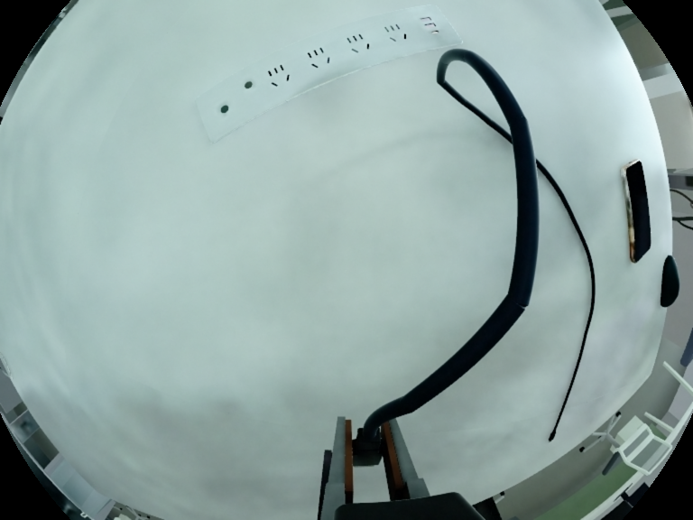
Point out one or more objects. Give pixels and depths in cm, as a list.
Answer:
- white power strip (383,34): 18.7 cm
- black usb cable (451,367): 5.5 cm
- dark phone (632,188): 20.0 cm

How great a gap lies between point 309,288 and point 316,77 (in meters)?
0.200

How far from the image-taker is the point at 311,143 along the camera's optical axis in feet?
0.706

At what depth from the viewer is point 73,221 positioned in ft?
0.746

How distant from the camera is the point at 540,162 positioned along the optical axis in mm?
207

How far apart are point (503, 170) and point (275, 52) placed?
253 millimetres

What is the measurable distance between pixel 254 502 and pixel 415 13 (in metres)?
0.802

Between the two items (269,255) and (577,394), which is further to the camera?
(577,394)

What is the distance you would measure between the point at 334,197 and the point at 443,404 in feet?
0.895

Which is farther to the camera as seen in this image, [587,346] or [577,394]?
[577,394]

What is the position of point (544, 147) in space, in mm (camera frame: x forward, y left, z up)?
(210, -217, 123)

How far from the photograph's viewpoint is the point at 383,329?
0.251m

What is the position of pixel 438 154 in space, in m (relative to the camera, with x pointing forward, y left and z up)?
(0.216, -0.085, 0.096)

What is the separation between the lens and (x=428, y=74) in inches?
7.83

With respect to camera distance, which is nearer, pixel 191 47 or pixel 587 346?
pixel 191 47

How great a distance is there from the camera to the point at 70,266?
0.241m

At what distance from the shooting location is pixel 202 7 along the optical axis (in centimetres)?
17.4

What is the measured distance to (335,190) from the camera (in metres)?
0.224
